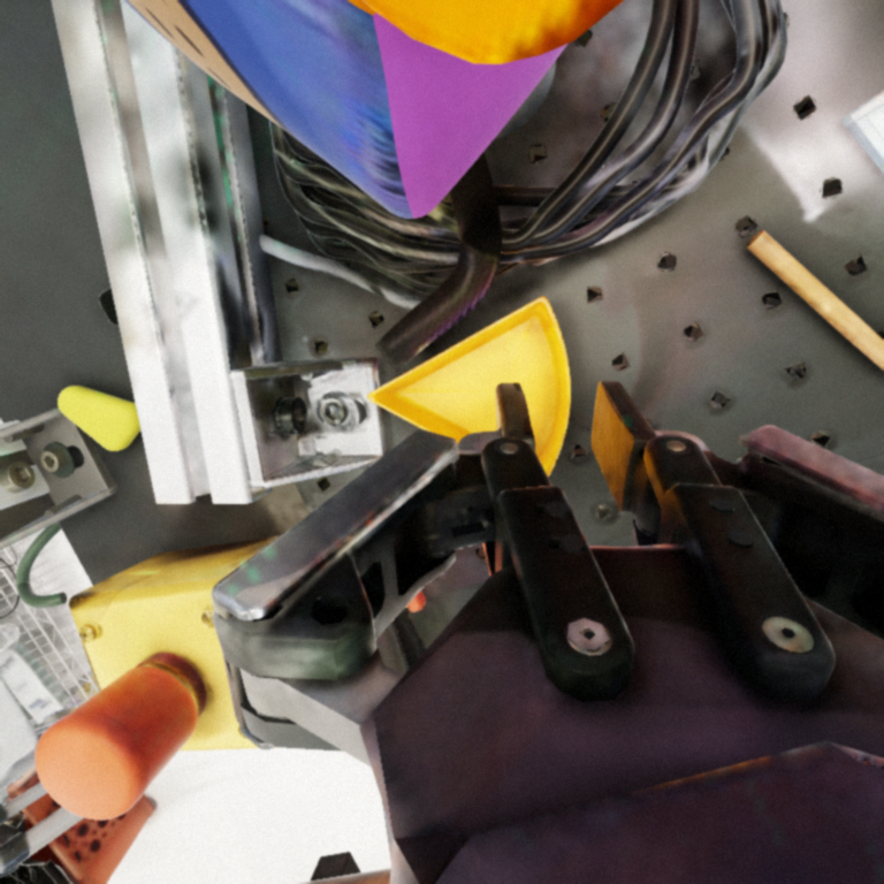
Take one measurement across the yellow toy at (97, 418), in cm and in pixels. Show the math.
Actual size ~ 2.1 cm
Opposite edges: (91, 437), (106, 393)
Size in the image = sqrt((106 - 91)**2 + (437 - 393)**2) = 46 px
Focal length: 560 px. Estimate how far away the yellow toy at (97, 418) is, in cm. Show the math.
Depth = focal length * actual size / size in the image = 560 * 2.1 / 46 = 25.6 cm
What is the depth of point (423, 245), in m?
0.172
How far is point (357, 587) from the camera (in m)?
0.087
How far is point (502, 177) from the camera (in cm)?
19.1
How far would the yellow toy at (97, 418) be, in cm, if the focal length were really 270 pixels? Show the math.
Depth = focal length * actual size / size in the image = 270 * 2.1 / 46 = 12.3 cm
